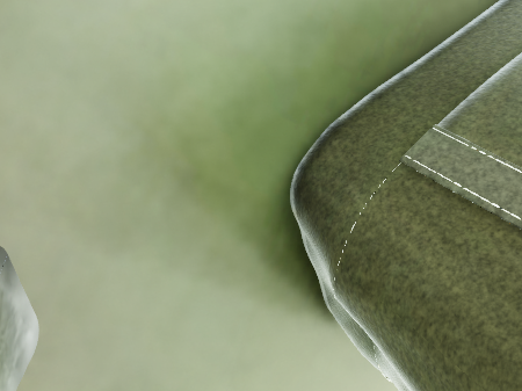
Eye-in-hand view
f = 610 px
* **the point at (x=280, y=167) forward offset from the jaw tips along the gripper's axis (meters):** 0.19
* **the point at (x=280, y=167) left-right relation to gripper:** left
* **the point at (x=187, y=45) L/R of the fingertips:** left
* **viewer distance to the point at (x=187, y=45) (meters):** 0.28
